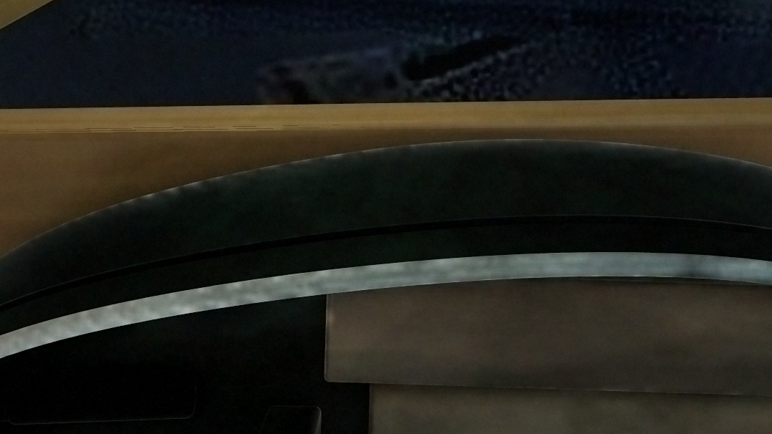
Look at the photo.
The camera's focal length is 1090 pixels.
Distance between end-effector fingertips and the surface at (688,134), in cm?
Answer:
approx. 4.9 centimetres
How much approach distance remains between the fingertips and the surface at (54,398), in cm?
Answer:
approx. 1.0 centimetres
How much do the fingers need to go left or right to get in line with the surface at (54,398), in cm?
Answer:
8.7 centimetres left
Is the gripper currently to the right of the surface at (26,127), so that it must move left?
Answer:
yes
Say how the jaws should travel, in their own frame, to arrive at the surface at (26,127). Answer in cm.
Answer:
9.2 centimetres left, 4.5 centimetres up and 2.1 centimetres forward
